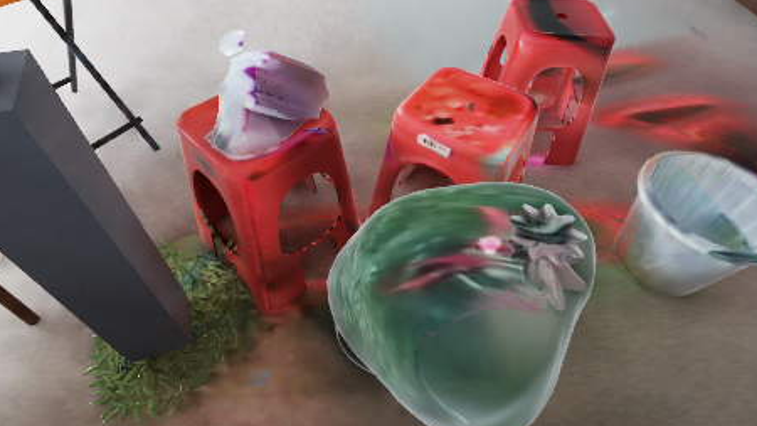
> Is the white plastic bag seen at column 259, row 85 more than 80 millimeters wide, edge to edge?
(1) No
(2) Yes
(2)
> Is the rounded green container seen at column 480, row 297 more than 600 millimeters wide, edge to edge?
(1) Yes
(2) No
(2)
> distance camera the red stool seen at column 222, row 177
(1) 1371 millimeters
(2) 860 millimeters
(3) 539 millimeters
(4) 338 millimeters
(2)
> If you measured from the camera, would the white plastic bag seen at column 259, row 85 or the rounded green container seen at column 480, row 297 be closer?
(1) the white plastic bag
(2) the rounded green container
(2)
